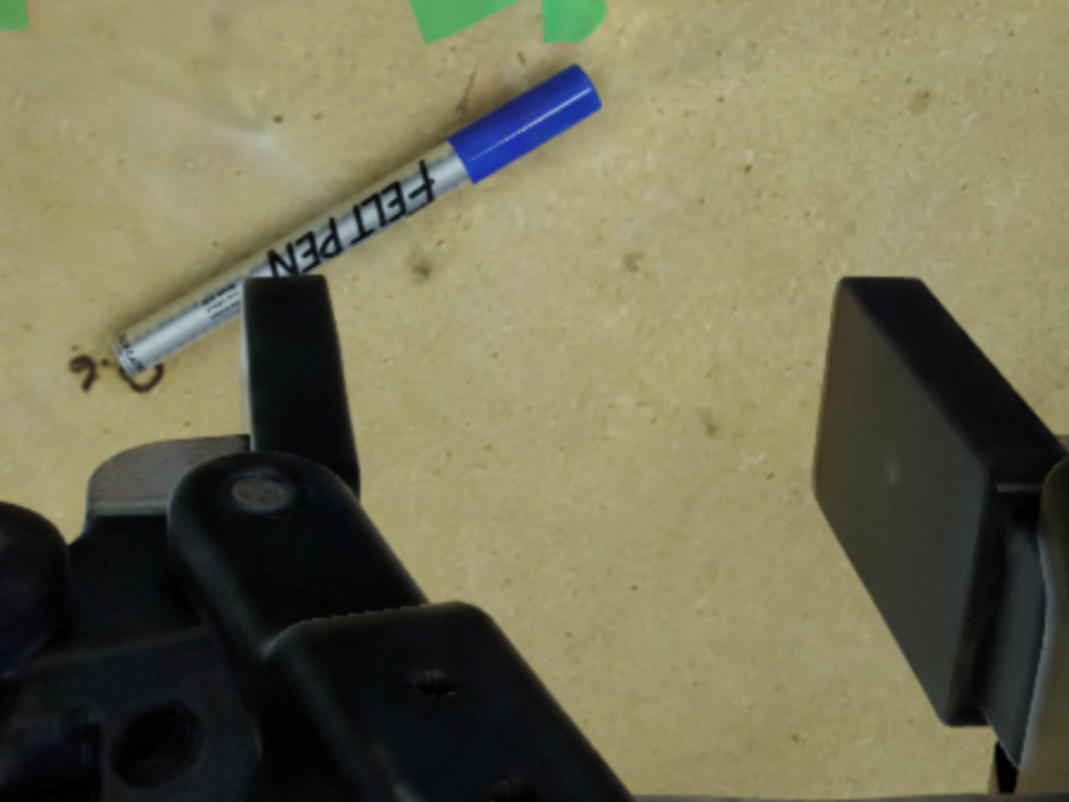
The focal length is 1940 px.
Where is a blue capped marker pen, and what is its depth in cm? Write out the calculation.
Position in the image: (375, 211)
Edge pixels: (118, 360), (460, 160)
Apparent span = √((460 - 118)² + (360 - 160)²) = 396 px
True span ≈ 11.8 cm
Depth = focal length · true span / apparent span = 1940 · 11.8 / 396 = 57.8 cm
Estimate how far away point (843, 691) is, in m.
0.726
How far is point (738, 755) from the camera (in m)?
0.728
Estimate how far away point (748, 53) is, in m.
0.600
